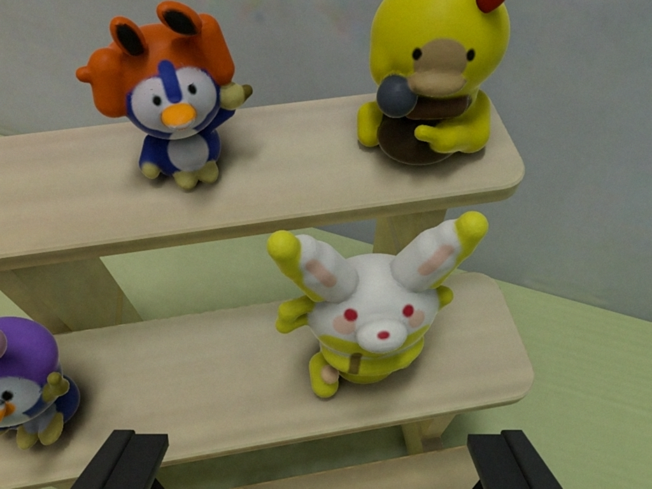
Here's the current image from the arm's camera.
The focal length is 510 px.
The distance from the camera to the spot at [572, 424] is 264 mm.
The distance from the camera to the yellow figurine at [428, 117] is 149 mm.
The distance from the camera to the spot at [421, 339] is 155 mm.
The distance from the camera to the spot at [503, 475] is 99 mm.
